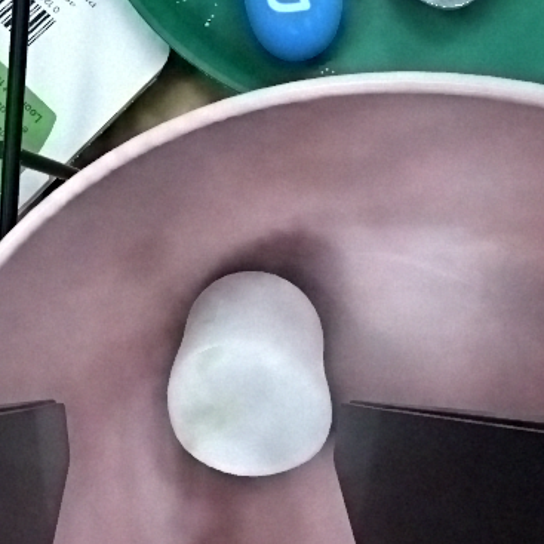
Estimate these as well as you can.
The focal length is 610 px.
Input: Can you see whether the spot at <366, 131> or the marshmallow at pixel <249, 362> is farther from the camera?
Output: The marshmallow at pixel <249, 362>
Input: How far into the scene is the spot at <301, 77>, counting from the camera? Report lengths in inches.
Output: 6.0 inches
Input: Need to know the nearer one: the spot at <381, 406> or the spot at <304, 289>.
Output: The spot at <381, 406>
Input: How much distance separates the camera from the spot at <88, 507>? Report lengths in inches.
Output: 5.1 inches
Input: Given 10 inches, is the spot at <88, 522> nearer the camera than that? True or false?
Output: True
